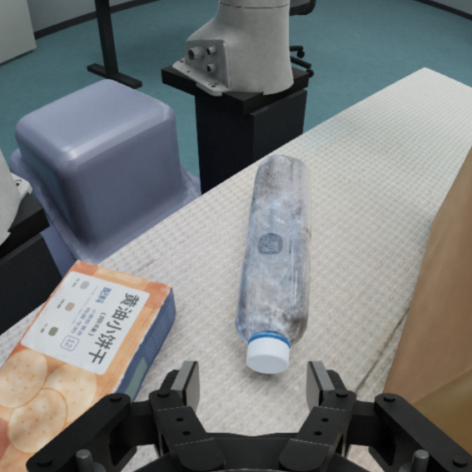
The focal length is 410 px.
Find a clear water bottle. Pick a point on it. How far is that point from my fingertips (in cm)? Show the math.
Where the fingertips would meet: pixel (252, 381), depth ≈ 19.7 cm
Clear water bottle: pixel (280, 277), depth ≈ 32.0 cm
Forward = object depth - fingertip depth = 32.0 - 19.7 = 12.3 cm
Right of the fingertips ≈ 2.2 cm
Down from the fingertips ≈ -4.7 cm
Total distance = sqrt(forward^2 + right^2 + down^2) = sqrt(12.3^2 + 2.2^2 + (-4.7)^2) = 13.3 cm
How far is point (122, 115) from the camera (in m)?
0.546
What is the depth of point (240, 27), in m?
0.540
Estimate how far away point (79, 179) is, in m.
0.509
